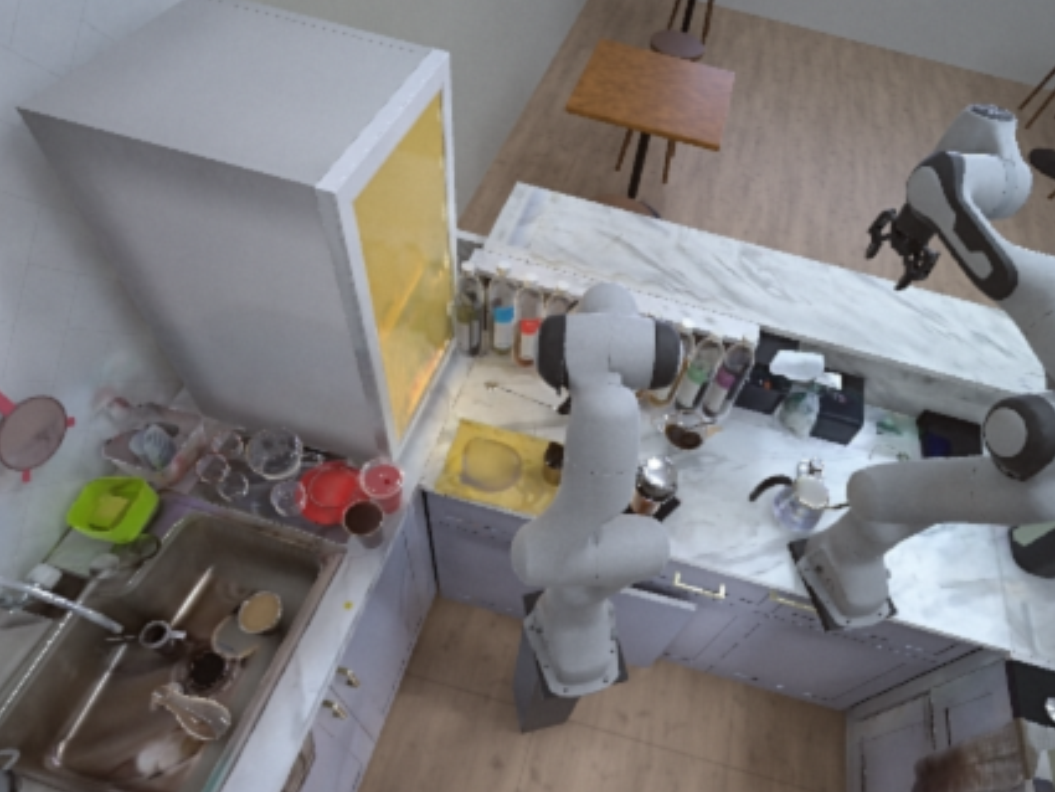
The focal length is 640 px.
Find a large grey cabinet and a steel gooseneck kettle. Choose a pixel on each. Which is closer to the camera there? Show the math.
Large grey cabinet: at (246, 137), depth ≈ 90.9 cm
Steel gooseneck kettle: at (810, 500), depth ≈ 144.9 cm
Depths: 90.9 < 144.9
Closer to the camera: large grey cabinet
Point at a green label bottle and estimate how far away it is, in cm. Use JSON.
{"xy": [698, 363], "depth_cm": 150.9}
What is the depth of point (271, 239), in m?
0.966
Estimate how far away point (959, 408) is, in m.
1.710
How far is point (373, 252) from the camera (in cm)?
104.3
